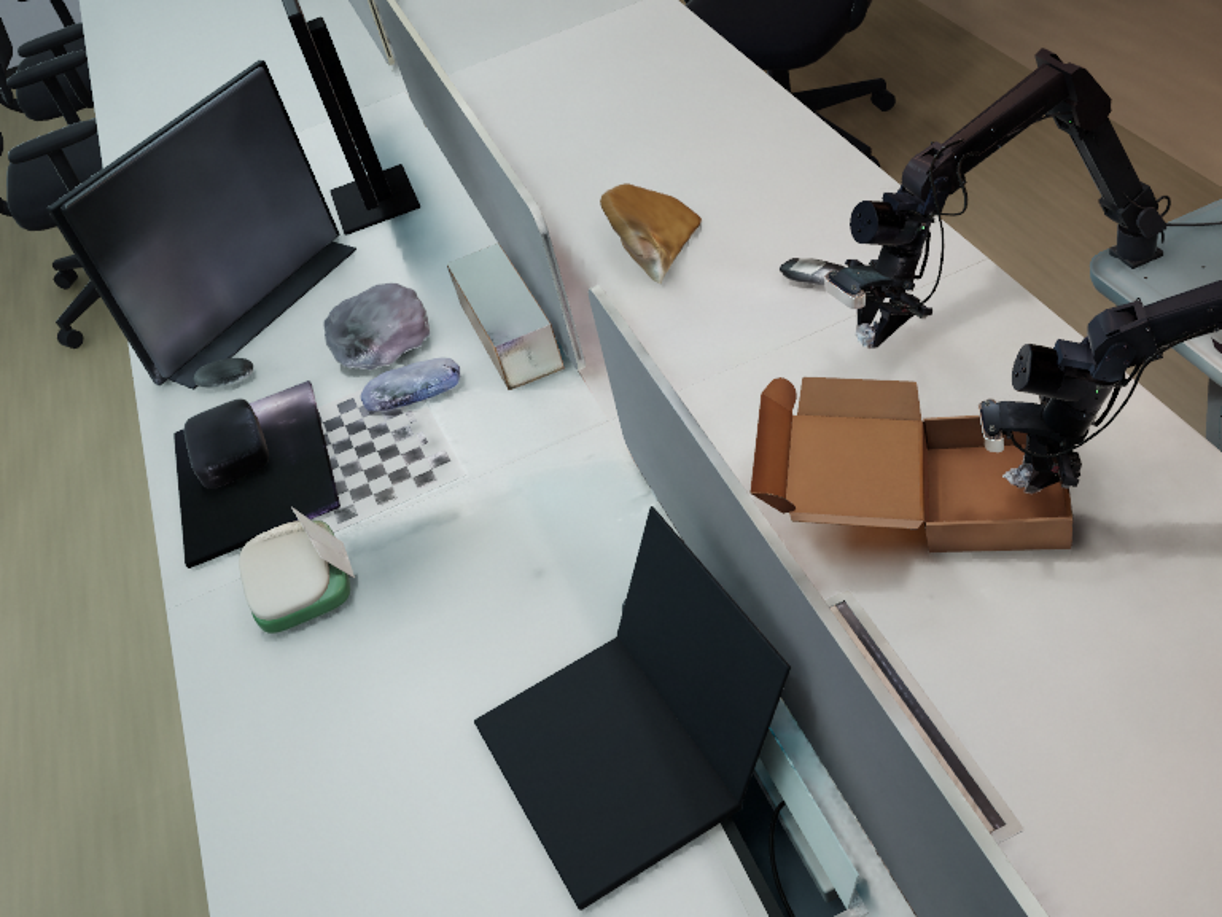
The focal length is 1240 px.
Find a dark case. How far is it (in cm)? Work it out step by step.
Position in the image: (228, 449)
Edge pixels: (189, 457), (260, 429)
Apparent size = √((260 - 189)² + (457 - 429)²) = 76 px
Real size ≈ 12.5 cm
Distance from the camera = focal length · real size / apparent size = 1240 · 12.5 / 76 = 203.9 cm
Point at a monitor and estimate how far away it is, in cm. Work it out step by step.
Position in the image: (174, 209)
Edge pixels: (149, 136), (276, 318)
Apparent size = √((276 - 149)² + (318 - 136)²) = 222 px
Real size ≈ 41.7 cm
Distance from the camera = focal length · real size / apparent size = 1240 · 41.7 / 222 = 232.9 cm
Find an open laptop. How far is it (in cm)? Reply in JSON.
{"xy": [611, 760], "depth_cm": 153.9}
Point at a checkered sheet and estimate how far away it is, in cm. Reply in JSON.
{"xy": [385, 478], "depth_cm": 202.4}
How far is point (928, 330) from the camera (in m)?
2.004
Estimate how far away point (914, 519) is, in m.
1.649
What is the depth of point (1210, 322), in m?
1.420
